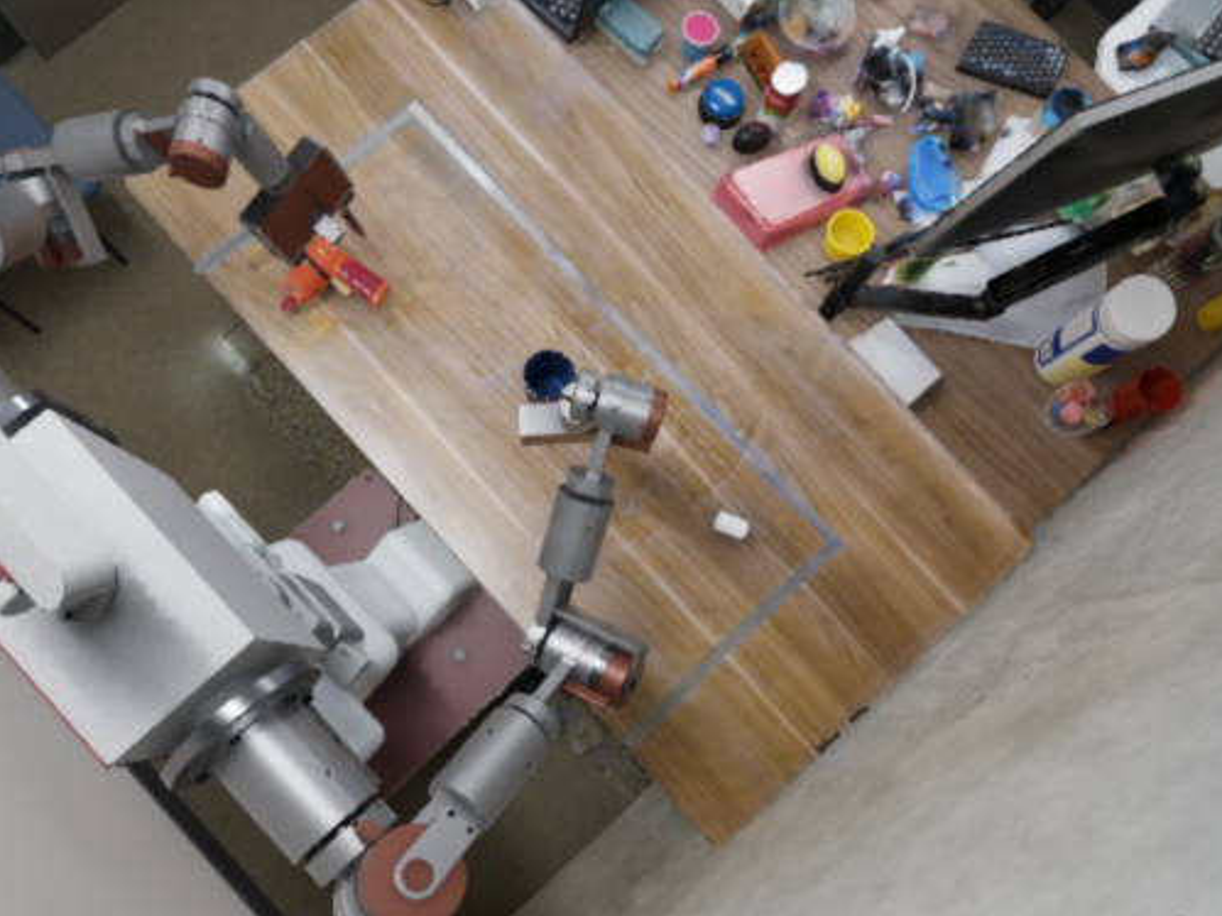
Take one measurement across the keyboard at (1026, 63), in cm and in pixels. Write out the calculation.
Physical size ≈ 18.4 cm
Edge pixels: (967, 44), (1060, 75)
Apparent size = √((1060 − 967)² + (75 − 44)²) = 98 px
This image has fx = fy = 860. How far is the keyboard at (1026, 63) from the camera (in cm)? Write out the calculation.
Depth = focal length × physical size ÷ apparent size = 860 × 18.4 ÷ 98 = 161.5 cm
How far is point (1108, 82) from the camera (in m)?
1.726
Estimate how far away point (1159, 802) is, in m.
0.656
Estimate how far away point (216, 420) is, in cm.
227.2
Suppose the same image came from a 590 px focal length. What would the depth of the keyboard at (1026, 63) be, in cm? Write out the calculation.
Depth = focal length × physical size ÷ apparent size = 590 × 18.4 ÷ 98 = 110.8 cm
